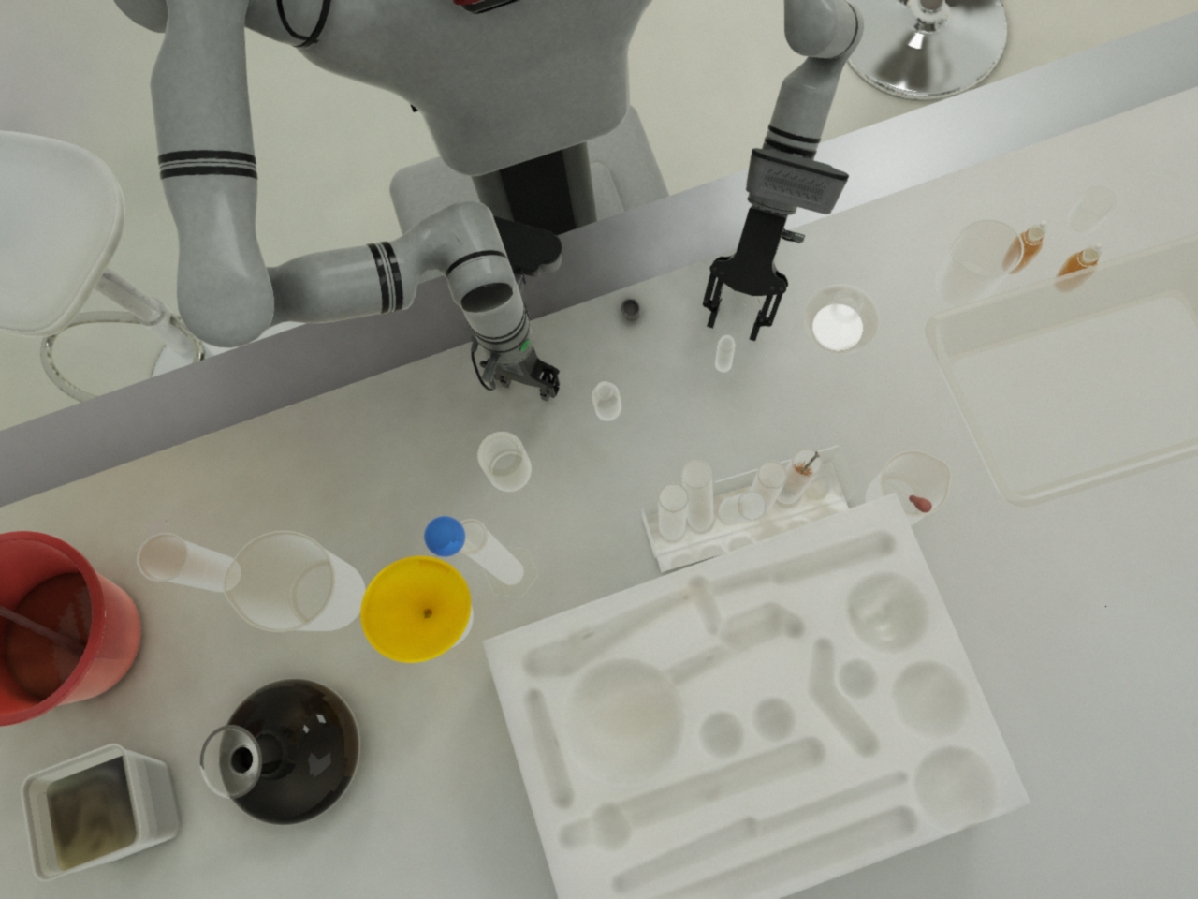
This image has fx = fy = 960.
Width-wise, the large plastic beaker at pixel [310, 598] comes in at 10.2cm.
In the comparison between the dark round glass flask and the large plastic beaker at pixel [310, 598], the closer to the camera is the dark round glass flask.
